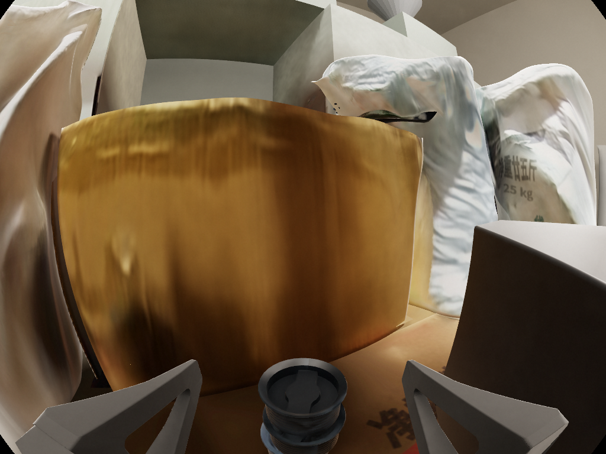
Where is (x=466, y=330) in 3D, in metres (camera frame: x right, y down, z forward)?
(0.149, 0.095, 0.184)

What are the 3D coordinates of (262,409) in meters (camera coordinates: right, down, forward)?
(-0.051, 0.232, 0.260)

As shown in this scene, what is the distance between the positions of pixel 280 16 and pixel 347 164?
0.997 m

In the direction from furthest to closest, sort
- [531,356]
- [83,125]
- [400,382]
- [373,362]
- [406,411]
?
1. [373,362]
2. [400,382]
3. [406,411]
4. [83,125]
5. [531,356]

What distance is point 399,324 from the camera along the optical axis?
44.4cm

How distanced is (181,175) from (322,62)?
0.877m

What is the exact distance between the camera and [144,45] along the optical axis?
33.84 inches

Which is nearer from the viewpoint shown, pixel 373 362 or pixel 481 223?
pixel 373 362

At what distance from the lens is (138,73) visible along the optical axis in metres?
0.883

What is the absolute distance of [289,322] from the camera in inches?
12.18

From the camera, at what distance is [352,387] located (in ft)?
0.988

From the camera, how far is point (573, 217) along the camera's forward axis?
30.0 centimetres

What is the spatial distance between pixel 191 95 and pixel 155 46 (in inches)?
13.93

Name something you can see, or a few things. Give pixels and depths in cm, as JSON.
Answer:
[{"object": "round cap", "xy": [290, 403], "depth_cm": 17.4}]

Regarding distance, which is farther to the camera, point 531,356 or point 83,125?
point 83,125

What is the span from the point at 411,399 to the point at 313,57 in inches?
44.73

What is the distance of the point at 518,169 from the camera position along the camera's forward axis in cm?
39.9

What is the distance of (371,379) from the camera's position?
31.5 cm
